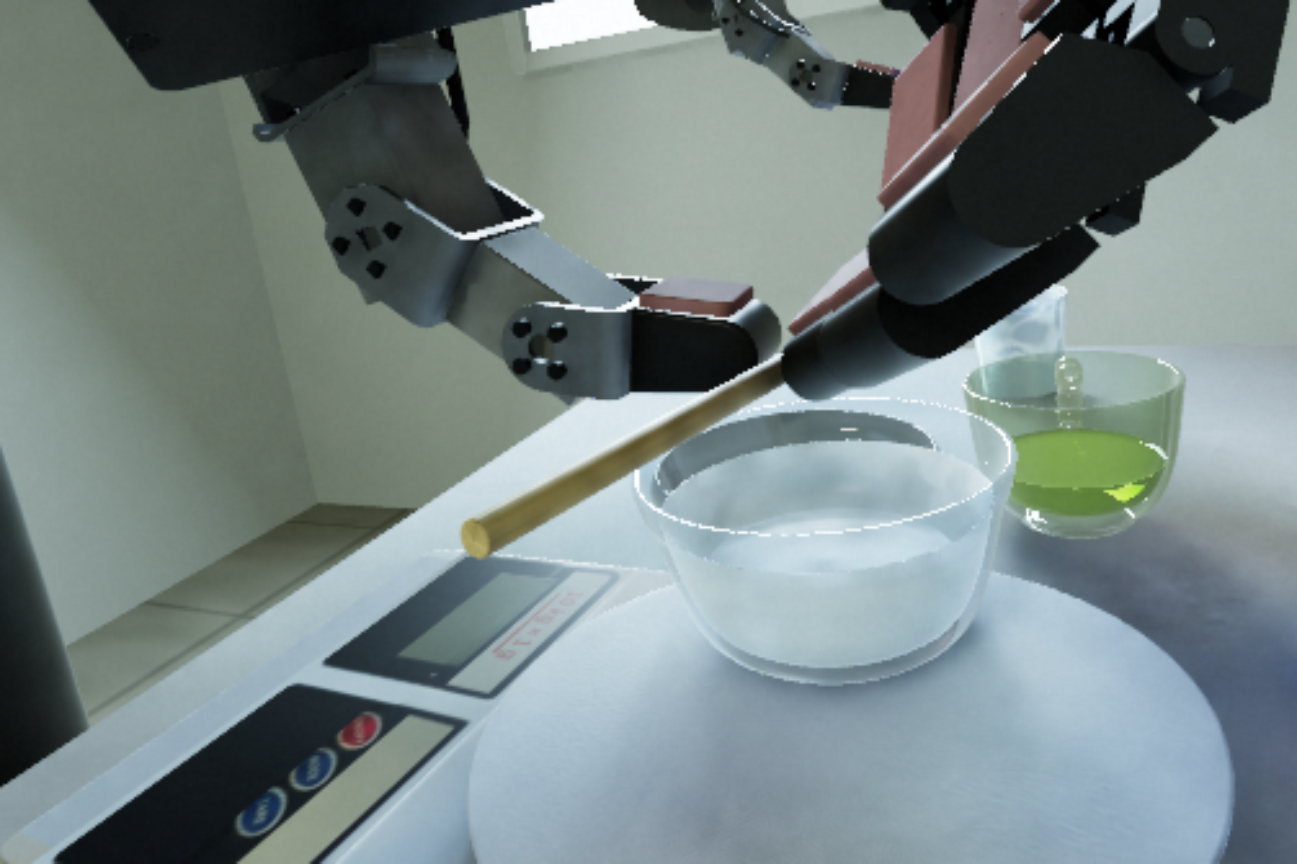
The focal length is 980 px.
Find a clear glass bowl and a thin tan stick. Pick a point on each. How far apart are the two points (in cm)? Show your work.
Clear glass bowl: pixel (839, 597), depth ≈ 18.5 cm
Thin tan stick: pixel (516, 519), depth ≈ 13.5 cm
Gap in the image plane ≈ 6.0 cm
Depth gap = 18.5 - 13.5 = 5.0 cm
Distance = √(gap in the image plane² + depth gap²) = √(6.0² + 5.0²) = 7.8 cm
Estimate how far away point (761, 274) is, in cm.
199.8
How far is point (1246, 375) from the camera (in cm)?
44.9
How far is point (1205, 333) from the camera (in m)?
1.67
